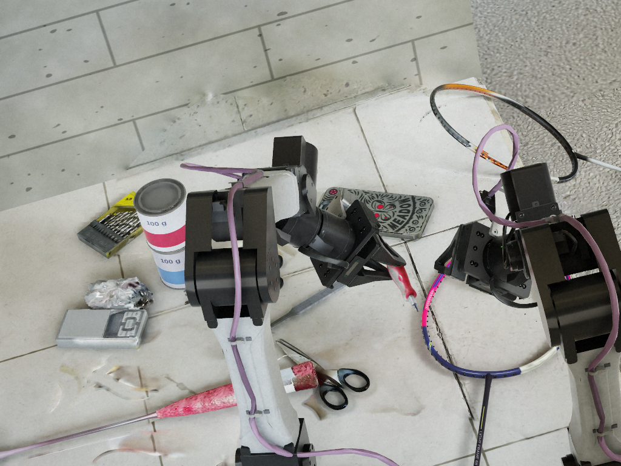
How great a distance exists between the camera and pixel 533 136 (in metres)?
3.301

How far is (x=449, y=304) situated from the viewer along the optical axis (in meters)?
2.534

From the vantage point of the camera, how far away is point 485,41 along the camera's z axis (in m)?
3.537

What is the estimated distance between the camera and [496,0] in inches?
142.80

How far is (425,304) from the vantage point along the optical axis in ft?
8.287

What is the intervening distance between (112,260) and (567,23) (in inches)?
46.35

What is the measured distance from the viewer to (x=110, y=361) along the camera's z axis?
257.9 cm

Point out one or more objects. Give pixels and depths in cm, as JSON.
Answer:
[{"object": "red handled screwdriver", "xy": [396, 272], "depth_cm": 243.2}, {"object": "drill bit case", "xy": [120, 232], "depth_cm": 275.4}, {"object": "silver pocket scale", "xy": [83, 326], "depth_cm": 261.1}]

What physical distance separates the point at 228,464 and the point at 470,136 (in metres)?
0.654

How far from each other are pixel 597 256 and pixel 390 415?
0.610m

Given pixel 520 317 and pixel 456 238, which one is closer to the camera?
pixel 456 238

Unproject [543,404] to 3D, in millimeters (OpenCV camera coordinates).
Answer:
(289, 213, 2380)

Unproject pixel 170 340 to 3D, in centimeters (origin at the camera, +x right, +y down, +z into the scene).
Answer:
(-18.9, 14.5, 258.7)

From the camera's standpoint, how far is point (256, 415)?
2128 mm

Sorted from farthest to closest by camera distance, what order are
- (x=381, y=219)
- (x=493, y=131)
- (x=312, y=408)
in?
(x=381, y=219) → (x=312, y=408) → (x=493, y=131)

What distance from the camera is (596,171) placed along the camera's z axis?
319.7 cm

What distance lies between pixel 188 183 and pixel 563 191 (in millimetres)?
701

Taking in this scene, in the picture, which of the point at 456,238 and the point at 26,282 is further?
the point at 26,282
